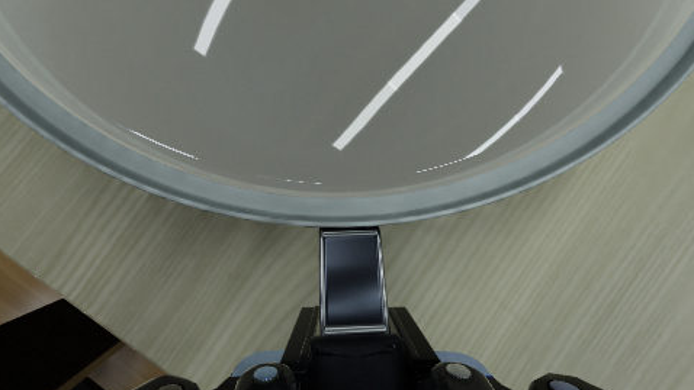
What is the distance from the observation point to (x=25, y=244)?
142mm

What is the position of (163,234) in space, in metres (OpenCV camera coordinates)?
(-0.097, 0.020, 0.147)

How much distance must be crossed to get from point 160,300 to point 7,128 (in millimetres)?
119

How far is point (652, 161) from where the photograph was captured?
16.7 cm

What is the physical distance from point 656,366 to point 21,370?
1.746 ft

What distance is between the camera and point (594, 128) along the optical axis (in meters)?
0.09

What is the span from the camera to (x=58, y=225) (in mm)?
143

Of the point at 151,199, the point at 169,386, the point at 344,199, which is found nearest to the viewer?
the point at 169,386

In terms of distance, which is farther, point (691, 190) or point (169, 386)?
point (691, 190)

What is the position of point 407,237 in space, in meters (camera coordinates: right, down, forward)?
(0.031, 0.021, 0.157)

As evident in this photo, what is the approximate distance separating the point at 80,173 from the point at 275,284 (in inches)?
4.59

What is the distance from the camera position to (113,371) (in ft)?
2.74

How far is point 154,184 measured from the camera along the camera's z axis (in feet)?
0.25

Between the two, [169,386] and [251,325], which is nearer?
[169,386]

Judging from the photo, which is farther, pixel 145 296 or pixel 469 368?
pixel 145 296

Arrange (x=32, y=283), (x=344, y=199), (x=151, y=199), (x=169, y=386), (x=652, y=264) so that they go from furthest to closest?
(x=32, y=283), (x=652, y=264), (x=151, y=199), (x=344, y=199), (x=169, y=386)

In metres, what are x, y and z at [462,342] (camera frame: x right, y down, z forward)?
(0.060, 0.078, 0.162)

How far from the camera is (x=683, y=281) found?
0.17 metres

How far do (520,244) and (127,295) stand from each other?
20.9 centimetres

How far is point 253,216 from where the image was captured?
75 mm

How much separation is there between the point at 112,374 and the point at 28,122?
111.1cm

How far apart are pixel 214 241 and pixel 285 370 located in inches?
4.13

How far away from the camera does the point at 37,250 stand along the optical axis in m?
0.14
